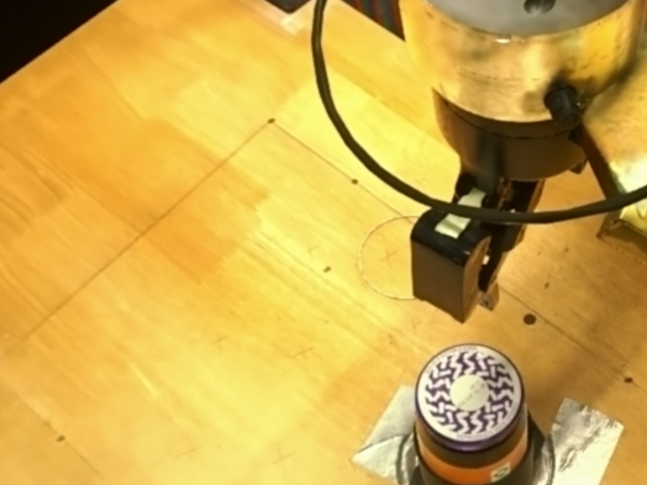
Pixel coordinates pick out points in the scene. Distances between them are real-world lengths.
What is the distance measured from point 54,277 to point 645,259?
617mm

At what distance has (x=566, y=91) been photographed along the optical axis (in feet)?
1.050

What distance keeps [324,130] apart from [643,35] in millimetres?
562

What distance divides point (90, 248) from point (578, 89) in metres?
0.603

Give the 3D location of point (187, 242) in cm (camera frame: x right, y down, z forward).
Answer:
(-10.8, 0.0, 85.0)

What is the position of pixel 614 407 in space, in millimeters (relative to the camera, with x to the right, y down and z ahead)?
(214, 123, 713)

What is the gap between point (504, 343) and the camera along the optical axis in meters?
0.755

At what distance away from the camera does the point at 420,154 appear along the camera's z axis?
86.2cm

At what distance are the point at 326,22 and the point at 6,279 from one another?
362 millimetres

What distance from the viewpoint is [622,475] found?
0.685 m

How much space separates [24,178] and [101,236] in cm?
9.8

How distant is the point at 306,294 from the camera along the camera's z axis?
0.806 meters

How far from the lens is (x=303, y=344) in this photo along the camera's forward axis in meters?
0.783

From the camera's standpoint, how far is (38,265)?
86.0 cm

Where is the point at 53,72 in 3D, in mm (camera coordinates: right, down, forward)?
(-240, -155, 972)

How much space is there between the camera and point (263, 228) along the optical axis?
2.775 feet

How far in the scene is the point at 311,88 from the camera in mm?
919
